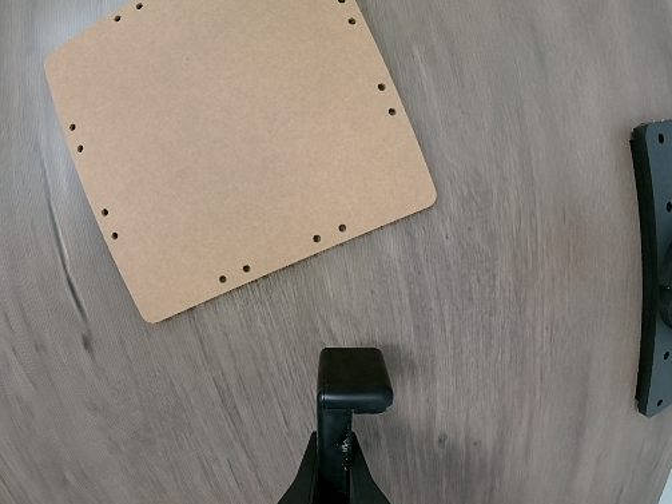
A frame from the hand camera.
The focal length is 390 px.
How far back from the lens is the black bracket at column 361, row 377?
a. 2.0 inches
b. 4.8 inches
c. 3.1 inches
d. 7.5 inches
b
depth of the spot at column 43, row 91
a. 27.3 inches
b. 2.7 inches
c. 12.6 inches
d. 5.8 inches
d
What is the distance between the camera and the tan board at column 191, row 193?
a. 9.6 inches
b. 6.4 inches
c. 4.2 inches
b
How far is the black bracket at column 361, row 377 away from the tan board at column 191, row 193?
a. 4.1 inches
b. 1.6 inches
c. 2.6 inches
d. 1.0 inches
a
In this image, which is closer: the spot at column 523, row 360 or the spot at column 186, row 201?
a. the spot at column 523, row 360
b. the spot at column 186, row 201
b
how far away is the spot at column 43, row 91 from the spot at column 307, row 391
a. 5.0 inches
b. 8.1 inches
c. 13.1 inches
b
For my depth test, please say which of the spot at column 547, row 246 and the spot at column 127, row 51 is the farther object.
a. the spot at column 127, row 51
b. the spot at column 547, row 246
b
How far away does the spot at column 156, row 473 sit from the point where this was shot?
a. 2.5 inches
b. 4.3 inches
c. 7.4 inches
c
